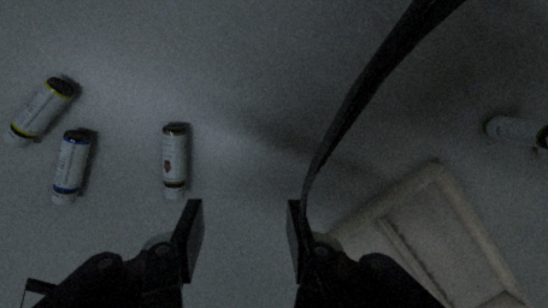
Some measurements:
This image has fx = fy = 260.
depth of the white vial at <177, 150>
Answer in millimetres.
Looks like 253 millimeters.
Please determine how far apart the white vial at <177, 150> and the spot at <440, 140> are. Answer in millimetres.
Looks like 299 millimeters.
The spot at <494, 77> and the spot at <118, 259>: distance? Answer in millimetres.
Around 390 millimeters, point to point.
What is the depth separation between the spot at <118, 259> and the spot at <136, 18>, the farther of the two? Answer in millimetres.
The gap is 141 millimeters.
what's the real distance the spot at <514, 283> to the spot at <136, 18>
Answer in millimetres.
It comes to 548 millimeters.
If I'm looking through this camera, how far away is the spot at <5, 102>? Answer in millimetres.
Estimated at 234 millimeters.
